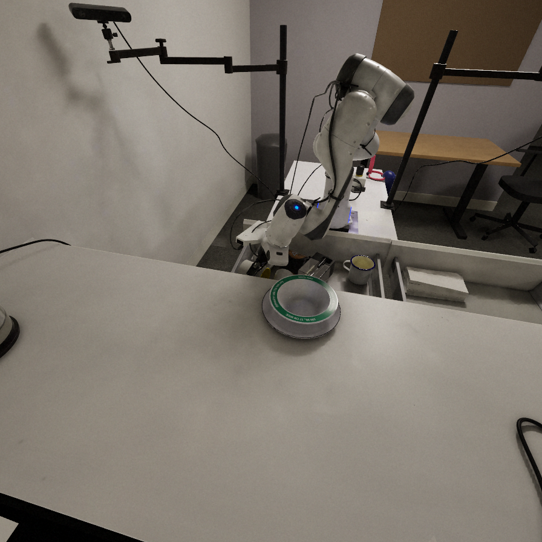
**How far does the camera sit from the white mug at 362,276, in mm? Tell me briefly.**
Looks like 1075 mm.

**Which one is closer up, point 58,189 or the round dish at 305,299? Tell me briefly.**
The round dish at 305,299 is nearer the lens.

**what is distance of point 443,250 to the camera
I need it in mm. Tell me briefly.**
I'd say 1081 mm.

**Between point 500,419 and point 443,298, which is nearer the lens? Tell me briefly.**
Point 500,419 is in front.

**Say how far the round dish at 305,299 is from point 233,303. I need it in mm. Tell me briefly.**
Best guess: 190 mm.

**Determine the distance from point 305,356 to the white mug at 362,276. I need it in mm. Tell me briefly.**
~548 mm

